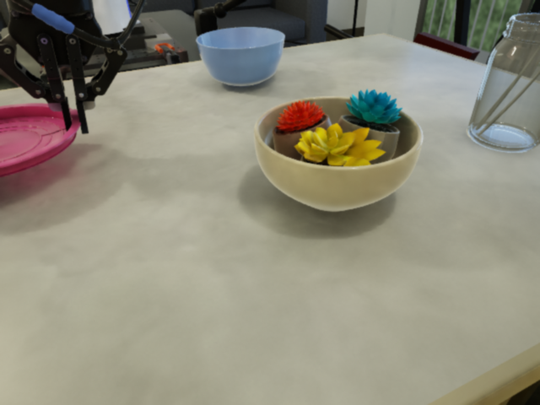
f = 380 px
How far is point column 83, row 348 from where the picture was taken? I'd estimate 25.1 centimetres.
The blue bowl at column 234, row 65 closer than 30 centimetres to the lens? No
For this image, determine the depth of point column 135, row 159. Point column 135, row 159 sits about 45.7 centimetres away.
Tell me how far it is between point column 135, row 159 and the blue bowl at column 234, row 65. My estimate is 23.7 centimetres.
Is point column 309, row 69 located more distant from the camera compared to point column 297, row 335? Yes
Checking: how far is point column 466, row 253 from my camera right now? Depth: 31.2 centimetres.
Estimate the camera's range to point column 510, row 382. The camera is 22.7 centimetres from point column 510, row 382.
